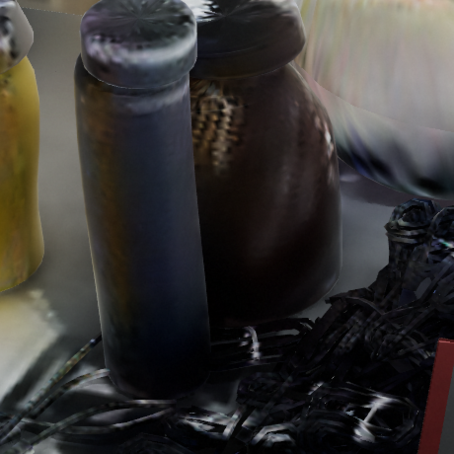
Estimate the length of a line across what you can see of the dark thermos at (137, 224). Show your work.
Actual span ≈ 5.8 cm
Opposite edges: (87, 229), (199, 220)
Span in the image = sqrt((199 - 87)^2 + (229 - 220)^2) = 112 px
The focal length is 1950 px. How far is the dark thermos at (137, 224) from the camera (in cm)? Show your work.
Distance = focal length * actual span / span in the image = 1950 * 5.8 / 112 = 101.0 cm
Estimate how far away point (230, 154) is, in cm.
104.9
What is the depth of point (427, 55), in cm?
110.8
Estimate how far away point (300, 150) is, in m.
1.07
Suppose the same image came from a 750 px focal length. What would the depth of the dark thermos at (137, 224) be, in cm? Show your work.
Distance = focal length * actual span / span in the image = 750 * 5.8 / 112 = 38.8 cm
